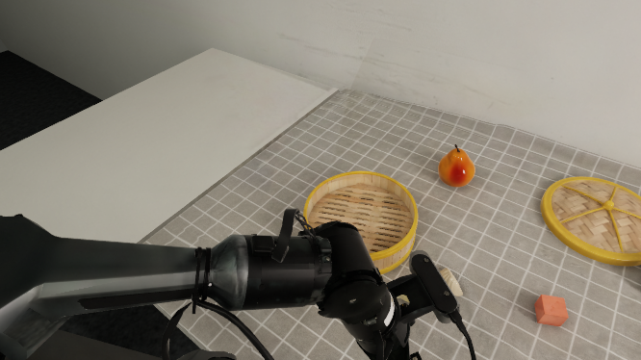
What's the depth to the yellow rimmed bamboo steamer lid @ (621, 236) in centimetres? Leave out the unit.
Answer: 68
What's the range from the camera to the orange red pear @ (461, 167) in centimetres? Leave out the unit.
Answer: 78
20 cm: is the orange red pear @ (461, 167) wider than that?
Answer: nope
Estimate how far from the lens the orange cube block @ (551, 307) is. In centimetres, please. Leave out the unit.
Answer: 58
